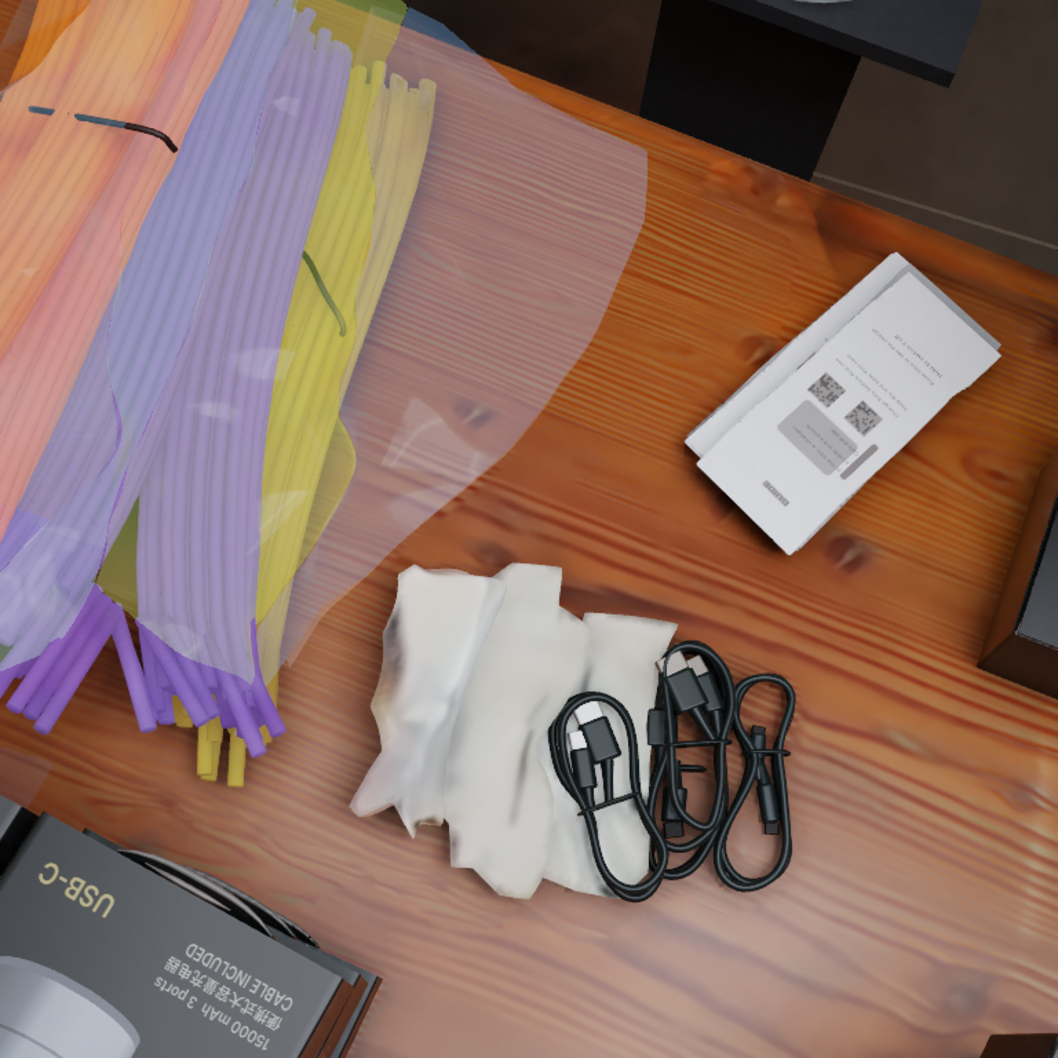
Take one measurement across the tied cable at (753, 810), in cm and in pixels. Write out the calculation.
True size ≈ 8.8 cm
Opposite edges: (751, 891), (757, 673)
Apparent size = √((757 − 751)² + (891 − 673)²) = 218 px
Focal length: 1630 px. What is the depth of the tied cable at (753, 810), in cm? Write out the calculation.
Depth = focal length × true size ÷ apparent size = 1630 × 8.8 ÷ 218 = 65.8 cm
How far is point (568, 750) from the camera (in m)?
0.652
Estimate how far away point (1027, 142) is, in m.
1.597
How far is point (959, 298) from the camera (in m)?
0.737
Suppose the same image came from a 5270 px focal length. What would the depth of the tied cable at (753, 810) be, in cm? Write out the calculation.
Depth = focal length × true size ÷ apparent size = 5270 × 8.8 ÷ 218 = 212.7 cm
